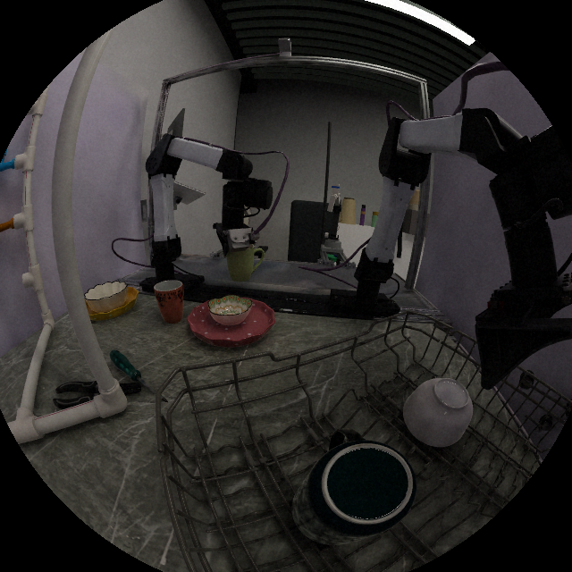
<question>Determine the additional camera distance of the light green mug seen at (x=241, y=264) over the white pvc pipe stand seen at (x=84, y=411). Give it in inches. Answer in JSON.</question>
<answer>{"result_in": 17.0}</answer>
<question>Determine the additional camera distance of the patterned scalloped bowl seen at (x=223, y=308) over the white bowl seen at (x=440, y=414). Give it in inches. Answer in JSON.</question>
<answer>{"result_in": 11.9}</answer>
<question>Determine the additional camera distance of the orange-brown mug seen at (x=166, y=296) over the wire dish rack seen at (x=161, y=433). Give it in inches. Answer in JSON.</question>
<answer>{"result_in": 11.2}</answer>
